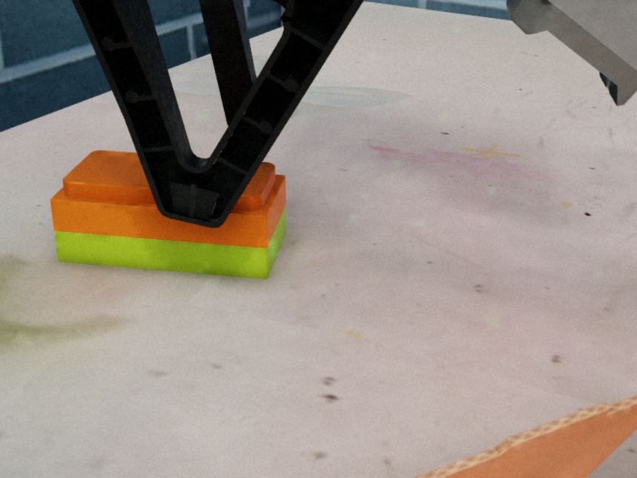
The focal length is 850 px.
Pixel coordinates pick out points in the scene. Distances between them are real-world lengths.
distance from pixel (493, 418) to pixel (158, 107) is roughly ten centimetres
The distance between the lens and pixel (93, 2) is eighteen centimetres.
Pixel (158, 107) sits nineteen centimetres from the camera.
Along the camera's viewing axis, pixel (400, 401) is twenty centimetres out.
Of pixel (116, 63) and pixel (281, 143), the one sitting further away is pixel (281, 143).
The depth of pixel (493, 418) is nineteen centimetres.
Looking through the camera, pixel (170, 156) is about twenty-one centimetres away.
